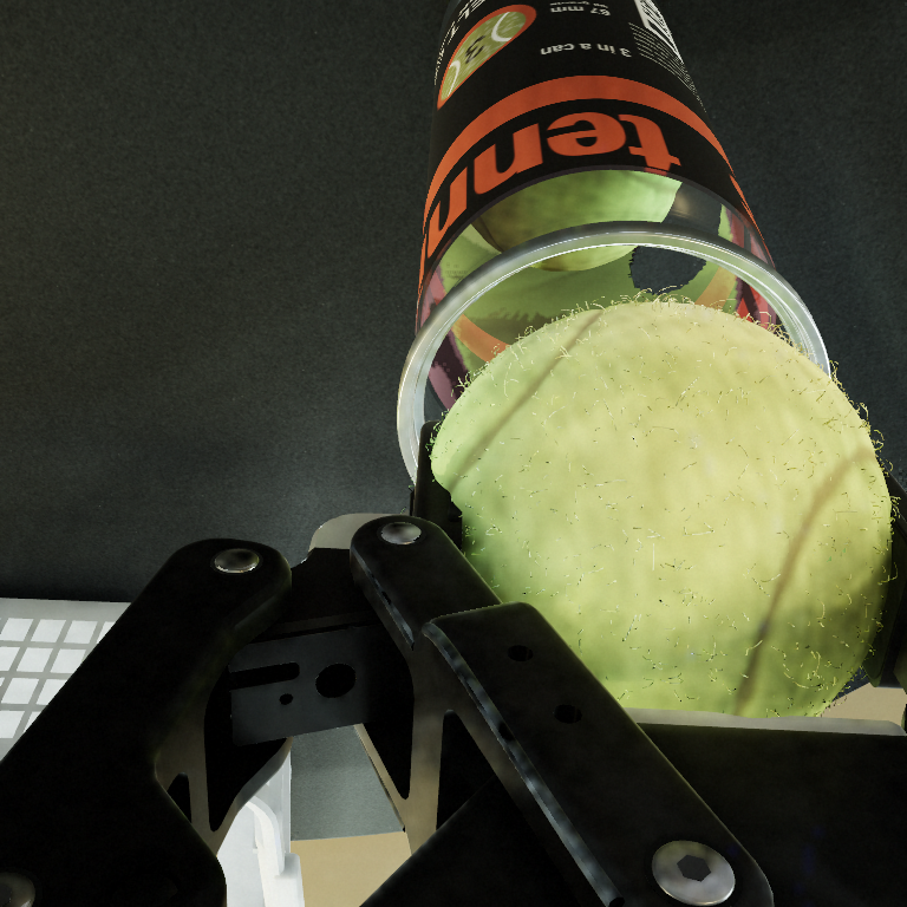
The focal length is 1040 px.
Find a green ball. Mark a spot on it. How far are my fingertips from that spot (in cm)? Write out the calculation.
Where the fingertips would meet: at (630, 469), depth ≈ 17.3 cm
Green ball: at (666, 504), depth ≈ 12.2 cm
Forward = object depth − fingertip depth = 12.2 − 17.3 = -5.1 cm
Right of the fingertips ≈ -0.4 cm
Down from the fingertips ≈ 0.3 cm
Distance = √(forward² + right² + down²) = √((-5.1)² + (-0.4)² + 0.3²) = 5.1 cm
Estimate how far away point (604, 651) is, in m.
0.125
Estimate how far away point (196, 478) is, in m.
0.484
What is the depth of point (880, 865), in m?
0.084
